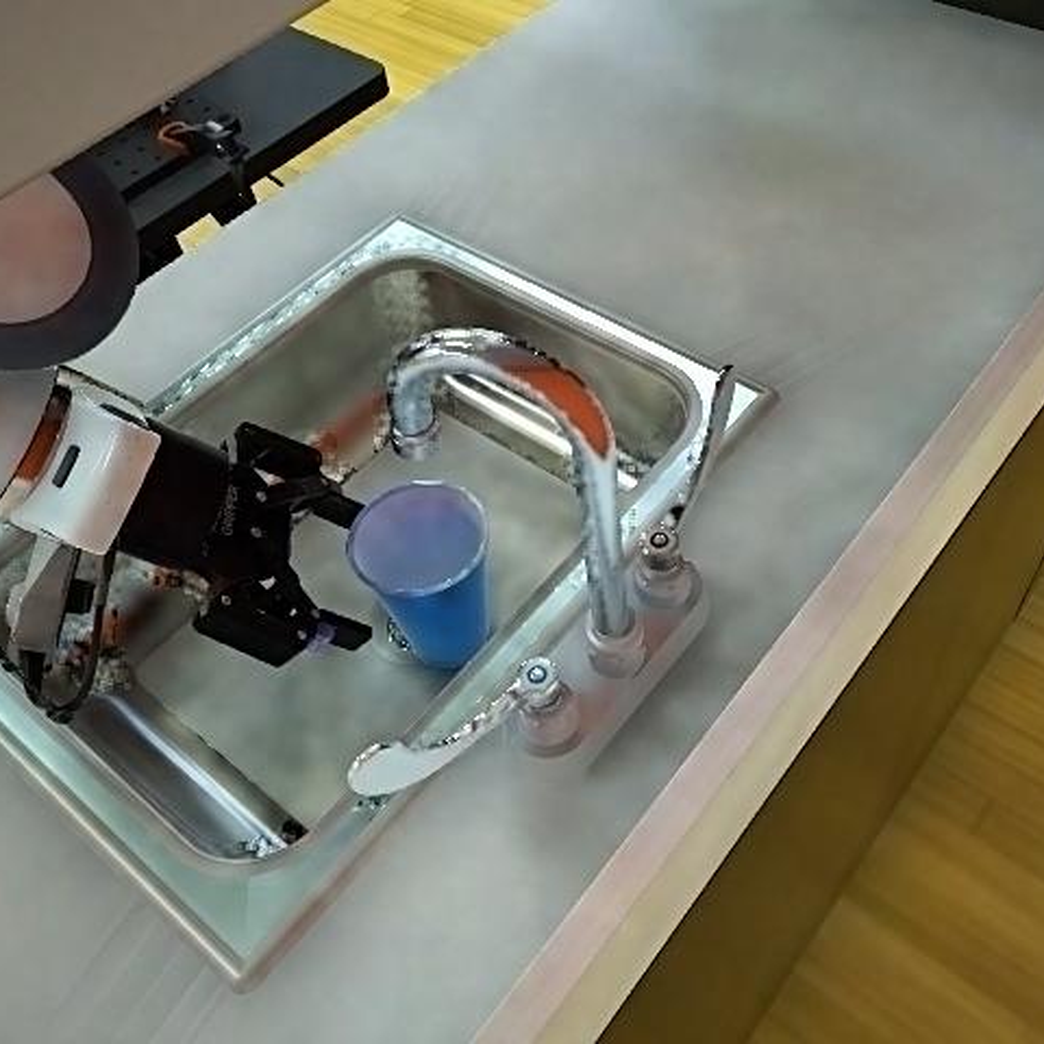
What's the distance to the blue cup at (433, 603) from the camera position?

Roughly 65 centimetres.

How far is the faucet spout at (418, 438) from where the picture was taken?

Roughly 46 centimetres.

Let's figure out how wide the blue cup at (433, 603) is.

Roughly 8 centimetres.

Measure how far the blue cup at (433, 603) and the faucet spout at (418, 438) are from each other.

Roughly 21 centimetres.

